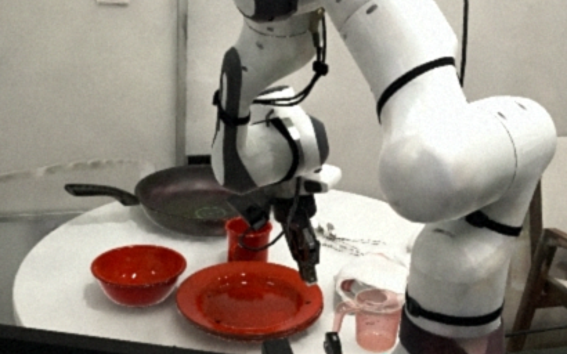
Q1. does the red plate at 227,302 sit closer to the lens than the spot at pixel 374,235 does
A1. yes

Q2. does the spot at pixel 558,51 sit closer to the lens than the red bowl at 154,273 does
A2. no

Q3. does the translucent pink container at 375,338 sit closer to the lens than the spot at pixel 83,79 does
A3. yes

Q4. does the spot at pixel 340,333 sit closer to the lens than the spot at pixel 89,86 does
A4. yes

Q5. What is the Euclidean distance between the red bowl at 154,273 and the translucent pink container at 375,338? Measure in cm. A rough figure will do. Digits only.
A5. 46

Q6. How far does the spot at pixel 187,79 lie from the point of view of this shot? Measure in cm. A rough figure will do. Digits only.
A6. 232

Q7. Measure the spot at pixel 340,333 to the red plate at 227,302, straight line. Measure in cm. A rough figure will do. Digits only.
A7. 21

